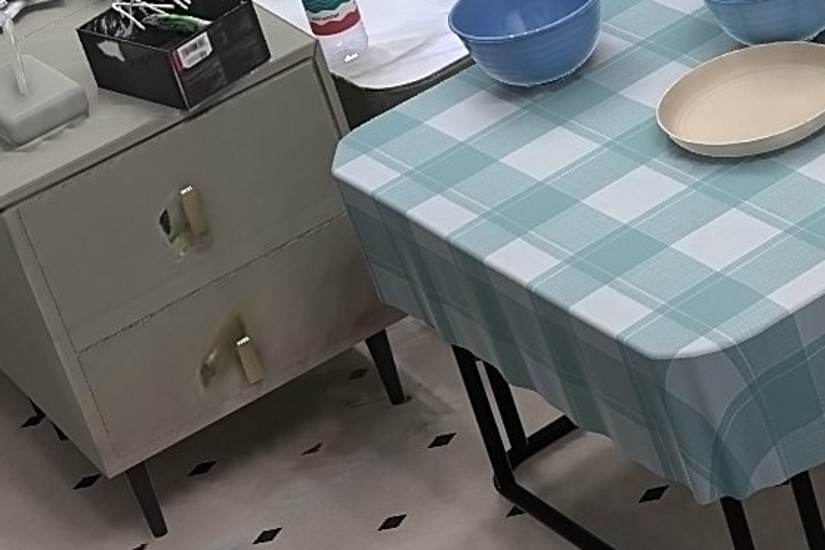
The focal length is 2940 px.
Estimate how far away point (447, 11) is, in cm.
357.6
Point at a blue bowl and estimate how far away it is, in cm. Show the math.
Location: (544, 34)
Edge pixels: (447, 23), (601, 23)
Size in the image = 601 - 447 = 154 px
Physical size: about 16.4 cm
Depth = focal length * physical size / size in the image = 2940 * 16.4 / 154 = 313.1 cm
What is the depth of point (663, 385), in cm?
259.9
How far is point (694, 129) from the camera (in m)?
2.93
